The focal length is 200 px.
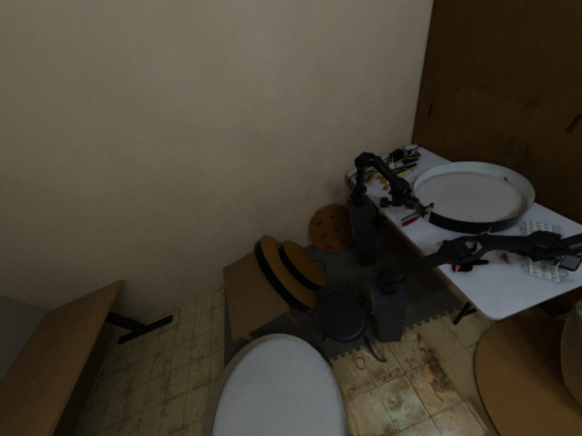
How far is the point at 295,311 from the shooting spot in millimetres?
1774

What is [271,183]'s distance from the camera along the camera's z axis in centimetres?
160.7

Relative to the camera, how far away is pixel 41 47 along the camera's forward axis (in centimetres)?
88.5

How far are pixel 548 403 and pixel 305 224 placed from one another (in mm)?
1782

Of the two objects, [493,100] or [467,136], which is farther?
[467,136]

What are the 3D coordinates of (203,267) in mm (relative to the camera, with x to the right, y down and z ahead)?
(-913, 514, 2036)

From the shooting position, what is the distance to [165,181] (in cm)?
139.1

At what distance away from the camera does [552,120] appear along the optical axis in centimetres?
89.1

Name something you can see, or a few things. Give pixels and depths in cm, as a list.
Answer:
- large round shallow container (453, 194): 118.4 cm
- white domed sheet (554, 271): 78.7 cm
- yellow-brown disc (297, 260): 167.3 cm
- black stool (345, 318): 117.0 cm

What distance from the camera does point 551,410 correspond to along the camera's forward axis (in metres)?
0.991

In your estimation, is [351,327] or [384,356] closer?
[351,327]

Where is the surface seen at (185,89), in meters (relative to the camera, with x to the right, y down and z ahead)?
(-0.592, -0.720, 1.100)

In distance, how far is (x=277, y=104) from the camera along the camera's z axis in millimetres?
1258

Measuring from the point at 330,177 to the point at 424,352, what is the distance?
1425mm

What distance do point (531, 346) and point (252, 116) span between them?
86.20 inches

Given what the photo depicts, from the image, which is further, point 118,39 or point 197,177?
point 197,177

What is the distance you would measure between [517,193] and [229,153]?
1.712 metres

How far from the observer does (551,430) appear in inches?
37.62
